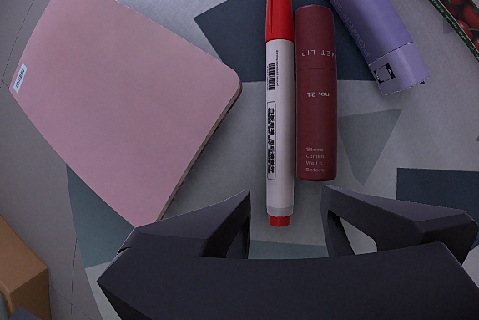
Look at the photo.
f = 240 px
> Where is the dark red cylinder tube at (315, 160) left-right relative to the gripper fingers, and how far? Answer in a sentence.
Centering the tool tip on the dark red cylinder tube at (315, 160) calls for a sideways translation of 15 millimeters to the right.
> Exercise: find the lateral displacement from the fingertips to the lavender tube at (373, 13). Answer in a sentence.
Lining my fingers up with the lavender tube at (373, 13) takes a sideways move of 44 millimeters to the right.
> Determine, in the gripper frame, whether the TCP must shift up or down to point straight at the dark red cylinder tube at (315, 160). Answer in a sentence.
To aim directly at the dark red cylinder tube at (315, 160), the end effector must shift, in its own frame, up.
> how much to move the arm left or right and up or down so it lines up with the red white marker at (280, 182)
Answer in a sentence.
For a straight-on approach to the red white marker at (280, 182), shift the end effector 2 millimeters to the left and 5 millimeters up.
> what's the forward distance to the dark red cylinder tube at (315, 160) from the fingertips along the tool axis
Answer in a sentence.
The remaining forward travel before the fingers are even with the dark red cylinder tube at (315, 160) is 8 millimeters.
